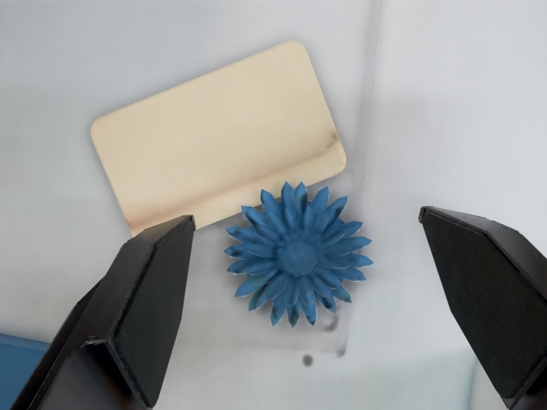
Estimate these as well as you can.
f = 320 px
Input: Figure out whether the blue flower at (311, 238) or the surface at (481, 261) is nearer the camera.
Output: surface at (481, 261)
Input: 5.3 centimetres: is the surface at (129, 221) farther than that from the camera? Return a boolean.
Output: True
Input: the surface at (299, 297) further than 30 centimetres from cam
Return a boolean.
Output: False
Input: Determine whether the surface at (325, 257) is positioned at a distance of less than 6 centimetres from the camera. Return a boolean.
Output: False
Input: What's the depth of the surface at (208, 107) in this frame? Measure in cm. Just the number.
Output: 12.5
Input: the depth at the surface at (173, 97)? Measure in cm. Just the number.
Output: 12.5
Input: Along the viewing direction, how far away is the surface at (340, 253)? Measure in cm. Just the number.
Output: 12.4
